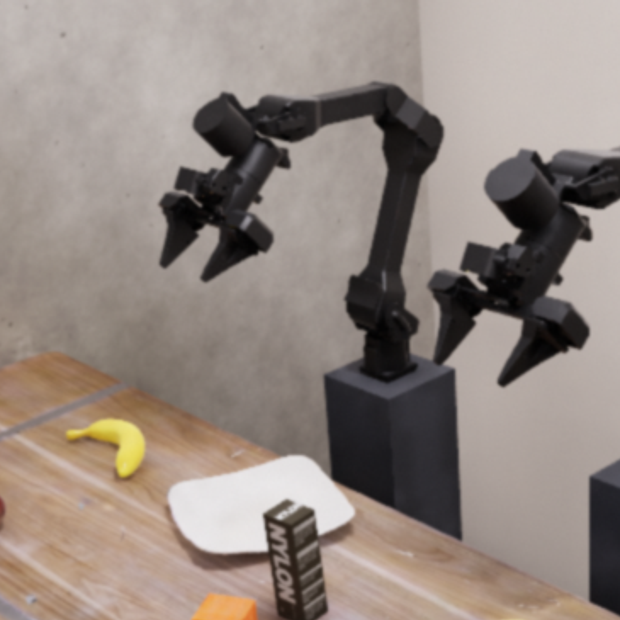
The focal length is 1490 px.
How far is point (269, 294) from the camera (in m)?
2.764
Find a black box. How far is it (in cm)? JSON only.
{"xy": [296, 559], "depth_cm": 163.2}
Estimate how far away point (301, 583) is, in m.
1.645
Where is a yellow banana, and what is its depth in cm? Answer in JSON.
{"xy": [131, 439], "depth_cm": 207.7}
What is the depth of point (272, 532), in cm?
164.5
